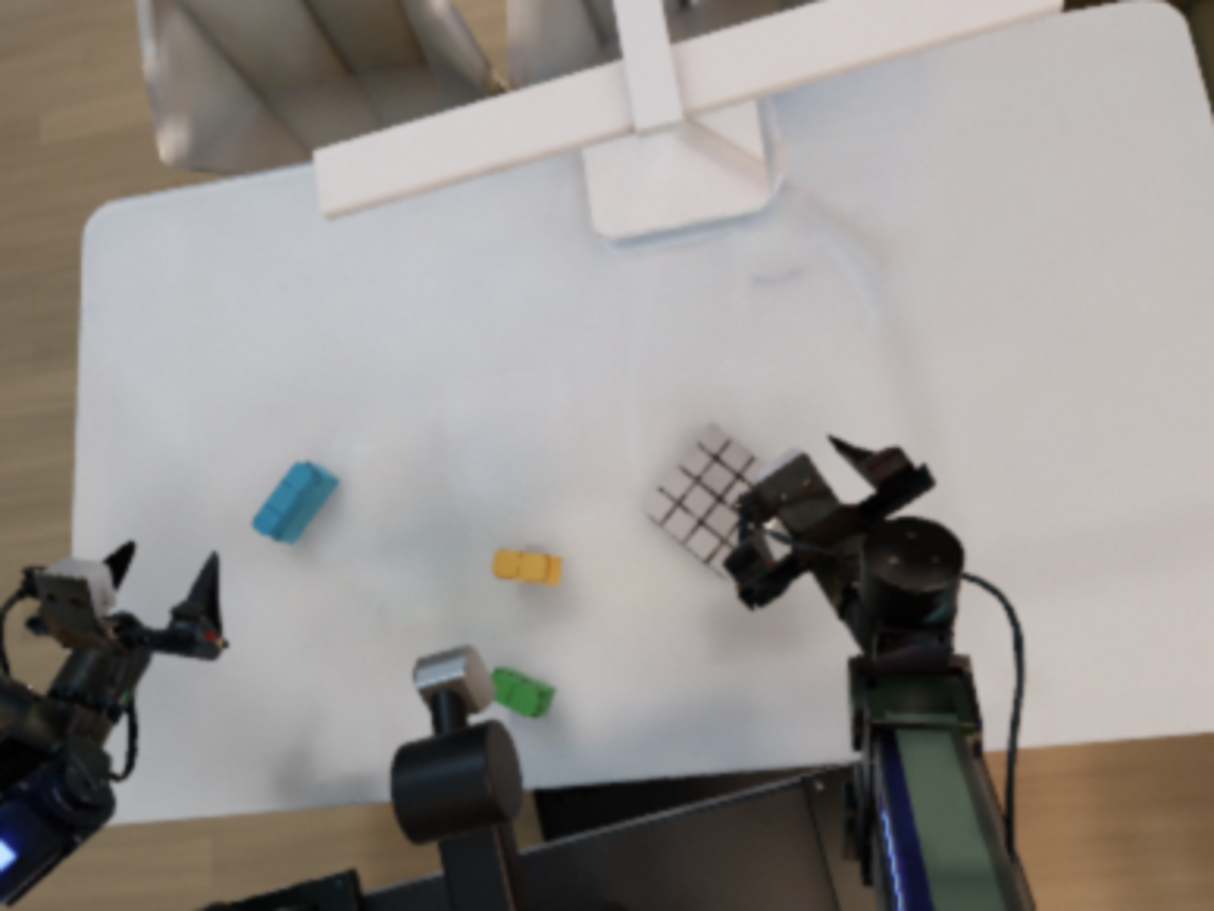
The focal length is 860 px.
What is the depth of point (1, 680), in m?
0.627
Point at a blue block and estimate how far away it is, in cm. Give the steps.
Position in the image: (301, 483)
Edge pixels: (269, 536), (321, 466)
Span in pixels = √((321 - 269)² + (536 - 466)²) = 87 px
Actual span ≈ 9.7 cm
Distance = focal length · actual span / span in pixels = 860 · 9.7 / 87 = 95.9 cm
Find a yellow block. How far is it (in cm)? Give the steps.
Position in the image: (545, 571)
Edge pixels: (491, 562), (559, 571)
Span in pixels = √((559 - 491)² + (571 - 562)²) = 69 px
Actual span ≈ 7.3 cm
Distance = focal length · actual span / span in pixels = 860 · 7.3 / 69 = 91.0 cm
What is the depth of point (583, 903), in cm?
71.5
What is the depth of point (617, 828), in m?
0.729
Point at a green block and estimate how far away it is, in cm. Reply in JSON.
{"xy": [539, 693], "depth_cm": 89.6}
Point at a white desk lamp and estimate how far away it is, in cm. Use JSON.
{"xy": [683, 148], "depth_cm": 102.4}
